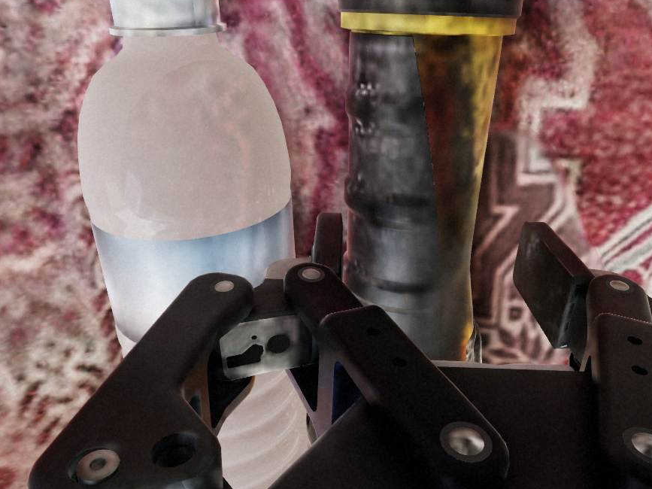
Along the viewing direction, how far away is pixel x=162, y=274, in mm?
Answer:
149 mm.
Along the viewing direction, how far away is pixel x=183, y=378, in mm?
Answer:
89 mm.
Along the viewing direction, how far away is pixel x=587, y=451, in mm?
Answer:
79 mm.
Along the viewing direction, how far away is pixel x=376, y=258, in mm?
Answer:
165 mm.
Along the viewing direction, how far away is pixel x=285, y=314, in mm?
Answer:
116 mm.
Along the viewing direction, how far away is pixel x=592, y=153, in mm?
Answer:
166 mm.
